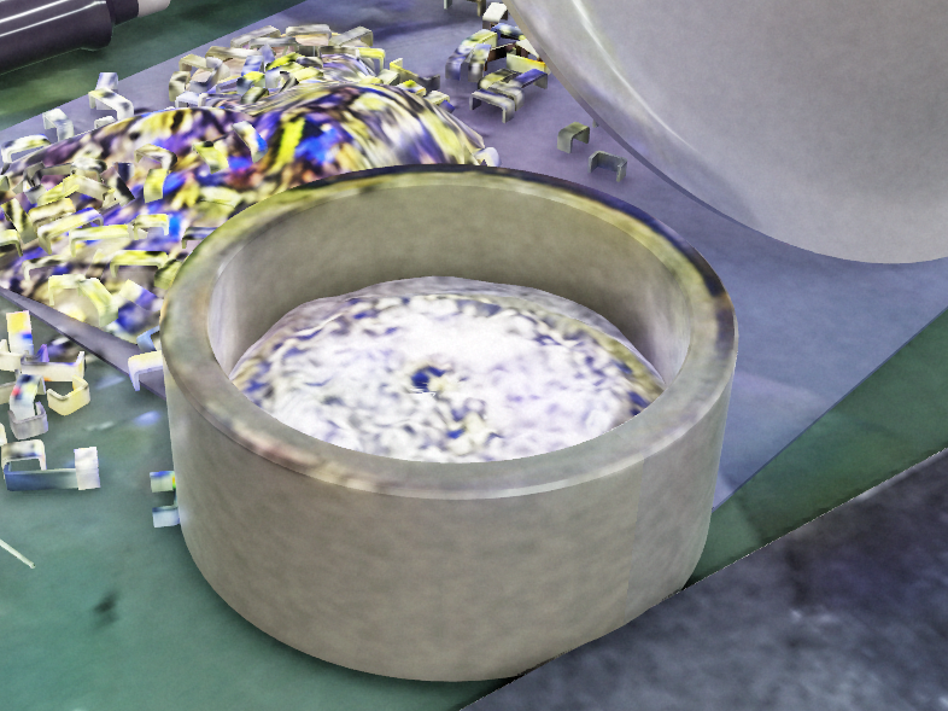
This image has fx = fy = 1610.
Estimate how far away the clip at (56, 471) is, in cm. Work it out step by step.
Real size ≈ 1.8 cm
Opposite edges: (4, 478), (98, 466)
Size in the image = √((98 − 4)² + (478 − 466)²) = 95 px
Distance = focal length × real size / size in the image = 1610 × 1.8 / 95 = 30.5 cm
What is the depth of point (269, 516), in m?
0.26
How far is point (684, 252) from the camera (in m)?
0.30
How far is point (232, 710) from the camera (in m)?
0.27
